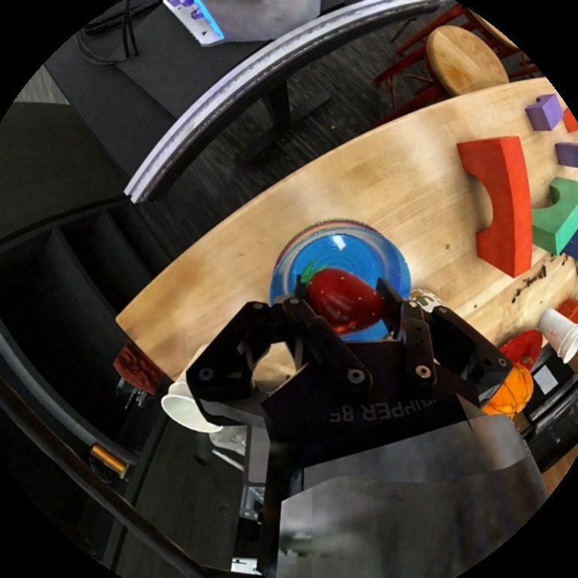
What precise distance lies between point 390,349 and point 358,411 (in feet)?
0.118

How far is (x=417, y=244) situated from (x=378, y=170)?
0.096 m

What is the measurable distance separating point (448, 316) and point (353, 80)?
1309 mm

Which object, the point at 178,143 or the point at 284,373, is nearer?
the point at 178,143

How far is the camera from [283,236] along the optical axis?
242 millimetres

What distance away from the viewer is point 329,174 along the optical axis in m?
0.210

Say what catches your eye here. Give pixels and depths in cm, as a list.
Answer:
- stool (445, 83): 33.4 cm
- red arch block (511, 249): 16.0 cm
- dark red slab (129, 360): 72.7 cm

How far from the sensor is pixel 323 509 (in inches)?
0.98

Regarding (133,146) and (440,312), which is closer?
(440,312)

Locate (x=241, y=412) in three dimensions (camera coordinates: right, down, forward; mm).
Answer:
(-16, 42, 69)

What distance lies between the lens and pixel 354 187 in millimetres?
214

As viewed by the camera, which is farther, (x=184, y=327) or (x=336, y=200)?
(x=184, y=327)

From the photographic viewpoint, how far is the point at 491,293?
25.7 centimetres

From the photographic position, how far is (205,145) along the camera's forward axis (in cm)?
25.5

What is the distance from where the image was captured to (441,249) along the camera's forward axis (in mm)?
236

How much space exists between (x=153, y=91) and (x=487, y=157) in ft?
1.253

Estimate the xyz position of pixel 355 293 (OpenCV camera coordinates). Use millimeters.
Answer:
(38, 2, 127)

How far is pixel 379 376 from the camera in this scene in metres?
0.073
